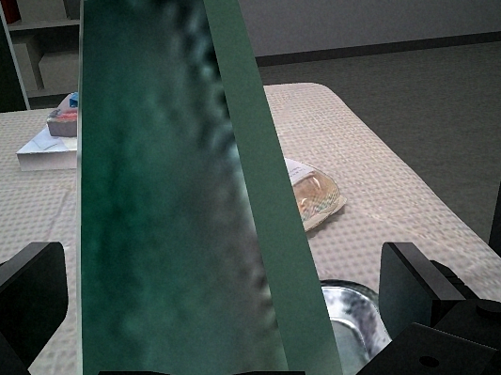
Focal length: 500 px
how far from the spot at (296, 172) are the gripper tips right now
=> 32.8 centimetres.
How far forward is the spot at (369, 339), measured from the fingertips along where the gripper points?
=> 16.5 centimetres.
Operator question: how far should I jog the arm left/right and up/down to center on the spot at (369, 339)?
=> Right: 8.7 centimetres; down: 11.9 centimetres.
